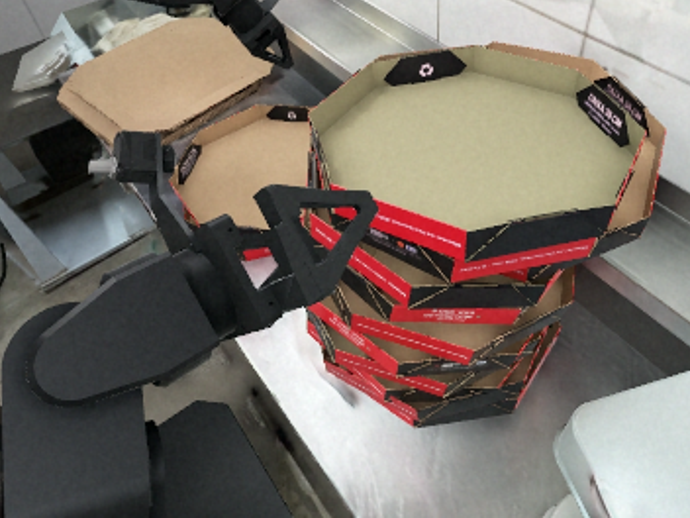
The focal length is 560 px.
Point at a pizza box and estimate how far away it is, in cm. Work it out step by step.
Location: (518, 183)
Edges: (321, 178), (638, 125)
Size in pixels = √((638 - 321)² + (178 - 125)²) = 321 px
Real size ≈ 36.2 cm
Distance = focal length × real size / size in pixels = 560 × 36.2 / 321 = 63.2 cm
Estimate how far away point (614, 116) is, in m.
0.65
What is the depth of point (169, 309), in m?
0.28
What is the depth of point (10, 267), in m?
2.20
